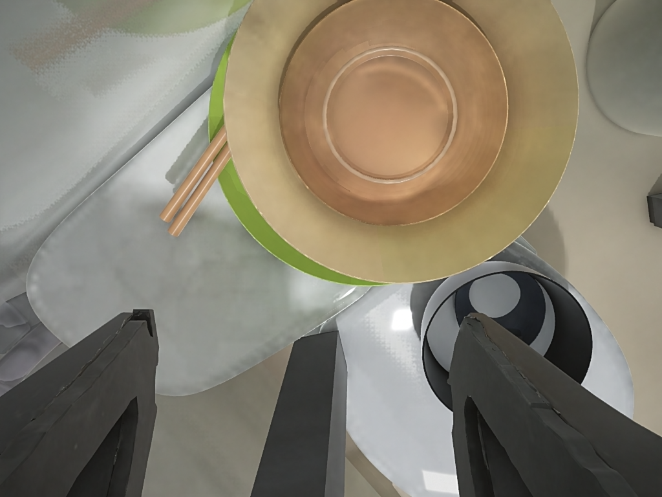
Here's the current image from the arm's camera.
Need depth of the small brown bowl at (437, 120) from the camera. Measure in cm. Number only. 34.6
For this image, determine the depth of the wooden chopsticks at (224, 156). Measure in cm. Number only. 34.6
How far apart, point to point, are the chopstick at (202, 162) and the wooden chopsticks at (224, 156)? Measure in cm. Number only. 1.4
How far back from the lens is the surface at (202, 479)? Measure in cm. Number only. 75.4
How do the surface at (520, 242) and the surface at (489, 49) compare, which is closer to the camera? surface at (489, 49)
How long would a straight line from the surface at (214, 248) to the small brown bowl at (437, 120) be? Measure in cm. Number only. 17.4
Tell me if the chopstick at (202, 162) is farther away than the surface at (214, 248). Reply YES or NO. NO
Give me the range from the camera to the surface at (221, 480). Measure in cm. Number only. 78.7
